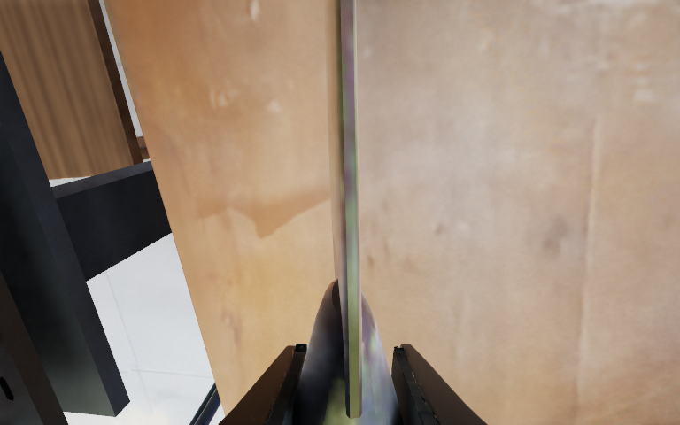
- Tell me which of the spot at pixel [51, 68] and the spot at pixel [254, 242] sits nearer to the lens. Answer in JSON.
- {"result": "spot at pixel [254, 242]"}
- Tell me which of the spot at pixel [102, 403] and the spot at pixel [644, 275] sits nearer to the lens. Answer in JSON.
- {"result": "spot at pixel [644, 275]"}
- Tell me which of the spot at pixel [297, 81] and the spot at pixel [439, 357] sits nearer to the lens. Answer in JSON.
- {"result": "spot at pixel [297, 81]"}
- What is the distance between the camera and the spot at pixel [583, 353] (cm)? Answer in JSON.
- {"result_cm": 16.5}
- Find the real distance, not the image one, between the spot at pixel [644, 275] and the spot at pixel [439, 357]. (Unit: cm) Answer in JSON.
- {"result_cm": 9.4}
